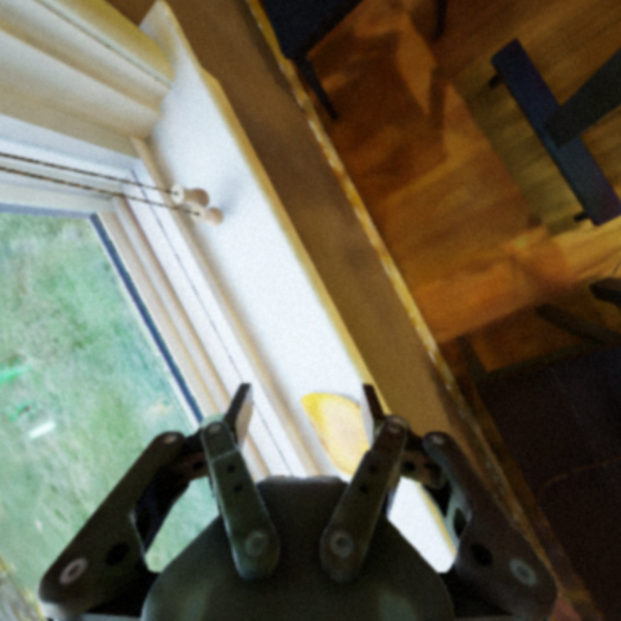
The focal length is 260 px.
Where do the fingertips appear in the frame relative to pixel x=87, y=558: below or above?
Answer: In the frame, the fingertips are above pixel x=87, y=558.
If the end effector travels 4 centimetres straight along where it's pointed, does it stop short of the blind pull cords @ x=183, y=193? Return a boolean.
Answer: True
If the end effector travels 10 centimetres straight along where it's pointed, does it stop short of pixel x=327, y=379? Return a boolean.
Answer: False
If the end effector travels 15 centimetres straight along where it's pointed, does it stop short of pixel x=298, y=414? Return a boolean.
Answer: False
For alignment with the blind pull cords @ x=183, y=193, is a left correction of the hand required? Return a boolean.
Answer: True
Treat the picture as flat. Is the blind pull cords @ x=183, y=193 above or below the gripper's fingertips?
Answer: The blind pull cords @ x=183, y=193 appears above the gripper's fingertips in the picture.
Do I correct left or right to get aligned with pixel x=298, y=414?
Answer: left
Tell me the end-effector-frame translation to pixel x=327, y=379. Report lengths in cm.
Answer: The hand-frame displacement from the fingertips to pixel x=327, y=379 is 1.8 centimetres right, 3.8 centimetres down and 7.5 centimetres forward.
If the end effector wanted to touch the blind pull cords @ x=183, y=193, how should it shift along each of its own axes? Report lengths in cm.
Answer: The gripper should go 10.6 centimetres left, 13.4 centimetres up and 8.4 centimetres forward.
